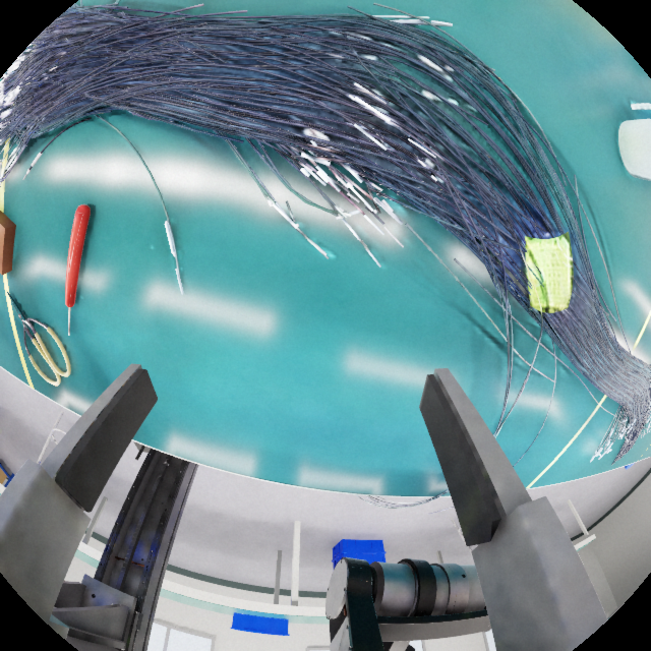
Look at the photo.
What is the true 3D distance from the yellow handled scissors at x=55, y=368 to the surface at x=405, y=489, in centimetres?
approximately 40.8cm
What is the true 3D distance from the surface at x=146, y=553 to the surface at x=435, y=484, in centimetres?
approximately 64.4cm
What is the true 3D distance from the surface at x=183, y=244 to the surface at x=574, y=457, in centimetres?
approximately 58.5cm
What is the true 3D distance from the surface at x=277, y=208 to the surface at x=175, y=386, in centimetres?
approximately 16.1cm
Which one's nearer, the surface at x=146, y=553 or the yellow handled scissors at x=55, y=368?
the yellow handled scissors at x=55, y=368
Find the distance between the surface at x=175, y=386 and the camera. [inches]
approximately 8.1in
